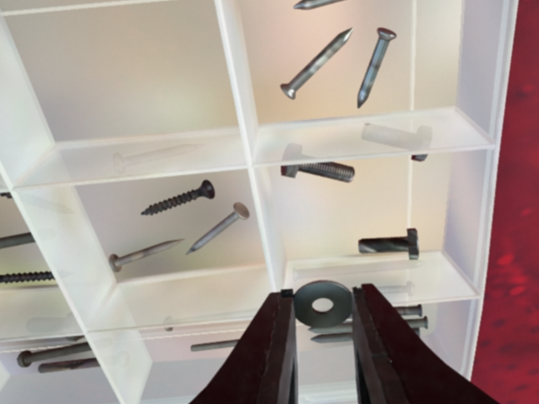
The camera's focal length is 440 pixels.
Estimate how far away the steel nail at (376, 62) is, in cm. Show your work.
True size ≈ 2.0 cm
Opposite edges: (366, 99), (387, 29)
Apparent size = √((387 - 366)² + (99 - 29)²) = 73 px
Distance = focal length × true size / apparent size = 440 × 2.0 / 73 = 12.1 cm
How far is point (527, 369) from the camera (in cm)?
19.4
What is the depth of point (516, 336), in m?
0.182
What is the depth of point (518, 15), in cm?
11.8
